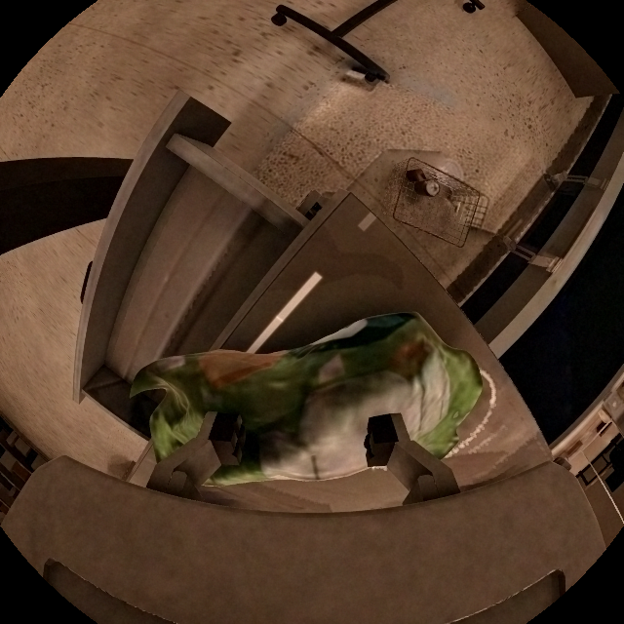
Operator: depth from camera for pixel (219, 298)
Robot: around 38.6 cm
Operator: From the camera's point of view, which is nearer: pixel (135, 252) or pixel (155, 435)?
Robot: pixel (155, 435)
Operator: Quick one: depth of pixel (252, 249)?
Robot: around 35.3 cm
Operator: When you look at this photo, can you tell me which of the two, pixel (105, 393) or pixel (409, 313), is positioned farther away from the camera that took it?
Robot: pixel (105, 393)
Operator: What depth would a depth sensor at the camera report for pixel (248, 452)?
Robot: around 11.4 cm
